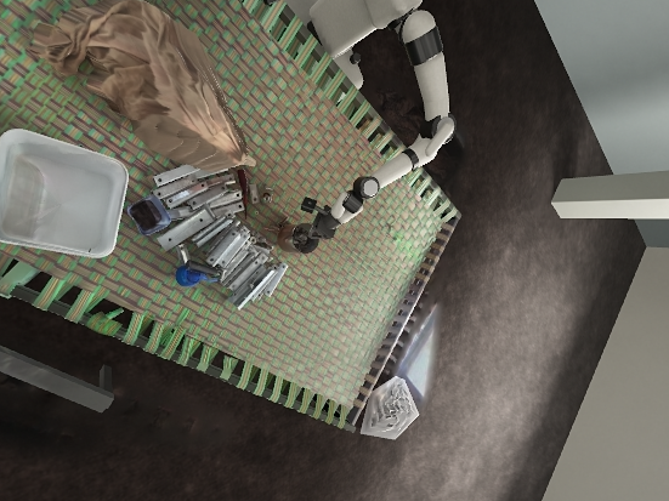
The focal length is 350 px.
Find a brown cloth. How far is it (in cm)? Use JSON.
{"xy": [131, 41], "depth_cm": 95.6}
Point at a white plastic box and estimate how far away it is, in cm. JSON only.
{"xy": [37, 180], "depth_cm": 90.4}
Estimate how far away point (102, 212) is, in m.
0.996
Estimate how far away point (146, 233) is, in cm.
105.5
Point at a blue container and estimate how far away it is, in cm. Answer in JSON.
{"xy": [151, 212], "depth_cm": 106.1}
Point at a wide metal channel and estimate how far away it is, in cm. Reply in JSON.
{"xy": [165, 240], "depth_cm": 109.9}
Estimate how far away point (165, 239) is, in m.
1.098
